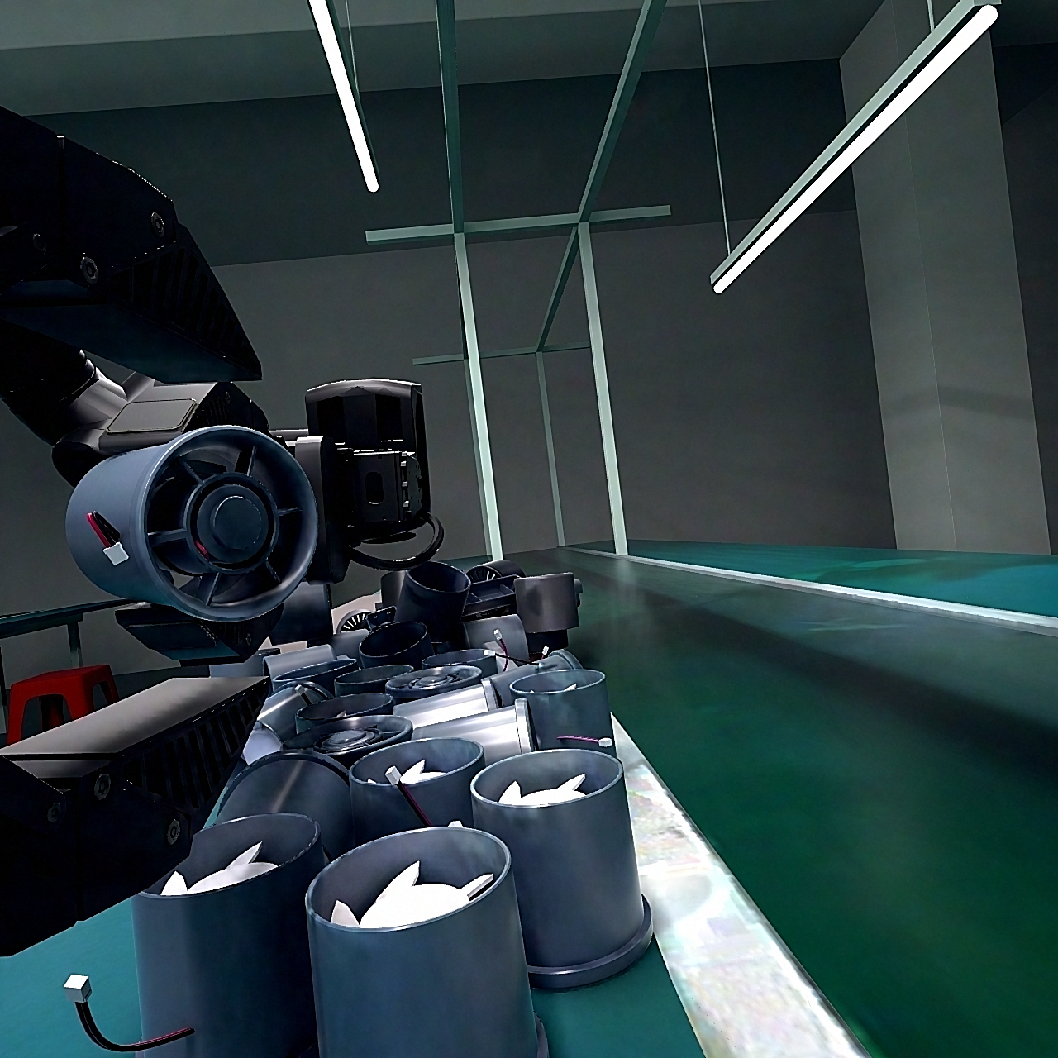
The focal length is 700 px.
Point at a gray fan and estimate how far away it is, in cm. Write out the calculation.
Pixel: (156, 504)
Endpoints: (171, 605), (218, 425)
Apparent span = √((218 - 171)² + (605 - 425)²) = 186 px
True span ≈ 5.5 cm
Depth = focal length × true span / apparent span = 700 × 5.5 / 186 = 20.7 cm
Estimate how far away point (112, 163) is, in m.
0.13
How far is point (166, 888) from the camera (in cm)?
21.3
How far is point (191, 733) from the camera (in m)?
0.15
